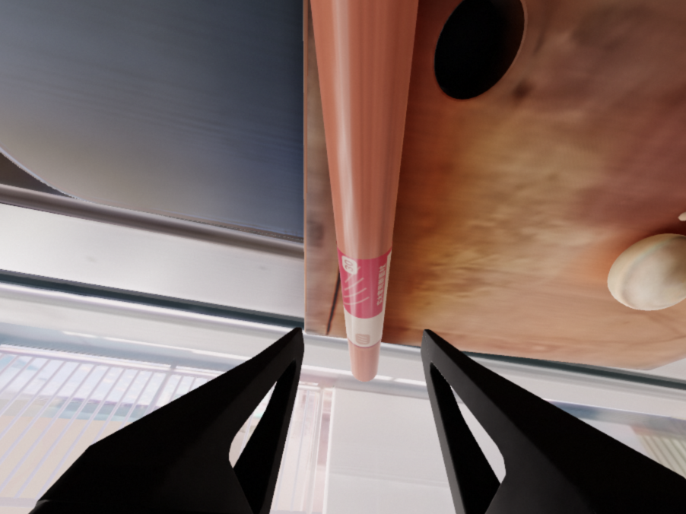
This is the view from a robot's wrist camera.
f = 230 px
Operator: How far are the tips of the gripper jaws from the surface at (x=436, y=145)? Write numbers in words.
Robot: ninety-eight millimetres
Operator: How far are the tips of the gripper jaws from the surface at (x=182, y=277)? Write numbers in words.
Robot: two hundred thirteen millimetres
